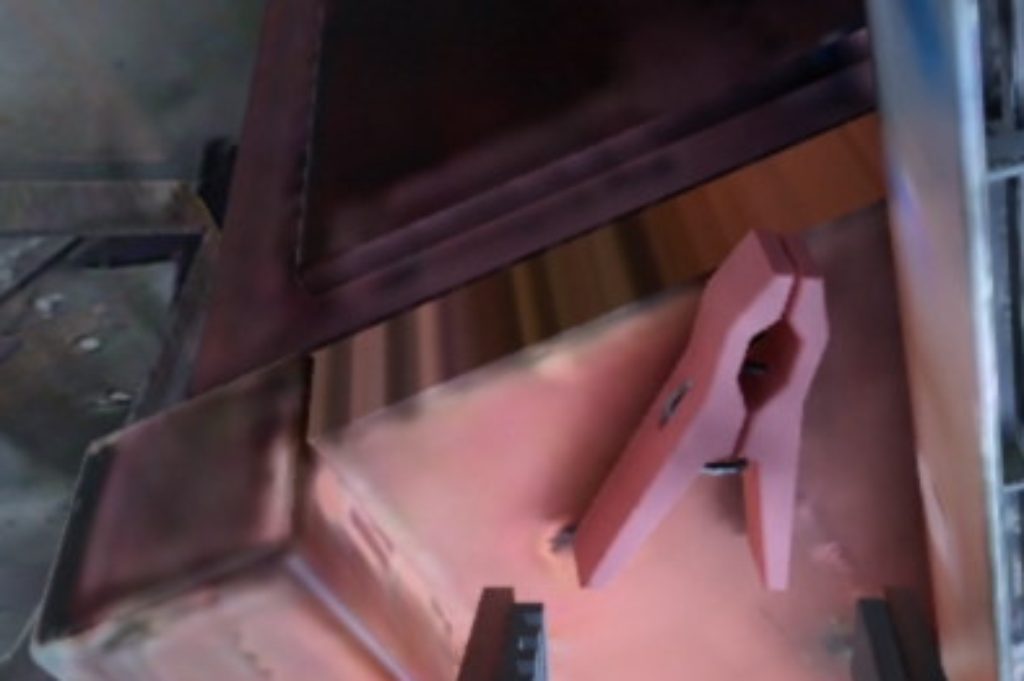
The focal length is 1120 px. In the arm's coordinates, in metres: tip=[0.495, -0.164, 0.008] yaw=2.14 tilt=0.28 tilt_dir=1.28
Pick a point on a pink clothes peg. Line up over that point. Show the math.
Pink clothes peg: at (757, 282)
Where the gripper would land: (656, 482)
Offset right in the image ≈ 0.010 m
Offset up in the image ≈ 0.038 m
Image right, in the arm's axes = (cos(yaw), sin(yaw)) = (cos(2.14), sin(2.14)) = (-0.539, 0.842)
Image up, in the arm's axes = (-sin(yaw), cos(yaw)) = (-0.842, -0.539)
Move = offset right × image right + offset up × image up = 0.010 × (-0.539, 0.842) + 0.038 × (-0.842, -0.539) = (-0.037, -0.012) m
New position = tip + move = (0.495, -0.164) + (-0.037, -0.012) = (0.458, -0.176) m
Distance to move = √((-0.037)² + (-0.012)²) = 0.039 m
Lined up to begin with (within 0.02 m)? 0.039 ≥ 0.02, so no
